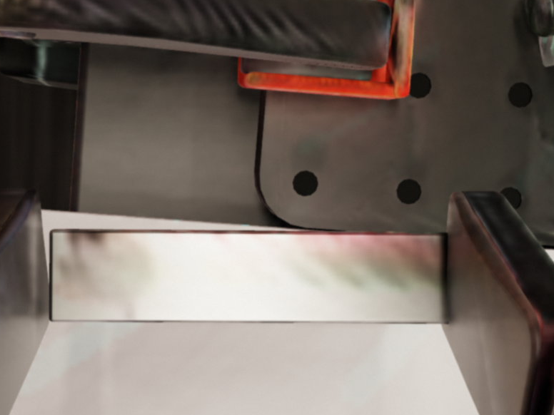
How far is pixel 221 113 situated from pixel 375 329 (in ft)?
0.217

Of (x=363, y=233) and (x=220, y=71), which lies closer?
(x=363, y=233)

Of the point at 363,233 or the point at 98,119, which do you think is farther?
the point at 98,119

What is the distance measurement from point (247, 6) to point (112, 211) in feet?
0.220

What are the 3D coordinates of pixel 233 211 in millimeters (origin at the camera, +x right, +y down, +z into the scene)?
(-11, 1, 210)

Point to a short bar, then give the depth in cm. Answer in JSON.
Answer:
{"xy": [384, 288], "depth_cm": 11.9}

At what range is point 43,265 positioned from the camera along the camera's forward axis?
12.0 centimetres

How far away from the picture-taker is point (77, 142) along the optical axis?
0.204 m

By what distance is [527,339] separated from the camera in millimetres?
88

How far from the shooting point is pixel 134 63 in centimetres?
20.4

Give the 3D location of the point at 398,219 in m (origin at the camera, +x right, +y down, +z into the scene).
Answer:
(0.029, 0.003, 0.202)

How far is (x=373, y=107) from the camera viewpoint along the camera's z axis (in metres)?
0.199

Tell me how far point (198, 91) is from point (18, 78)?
73 millimetres

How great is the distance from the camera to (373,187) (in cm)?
20.1

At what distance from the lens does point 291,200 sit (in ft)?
0.651

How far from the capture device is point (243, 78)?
188mm

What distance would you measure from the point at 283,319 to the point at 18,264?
37mm
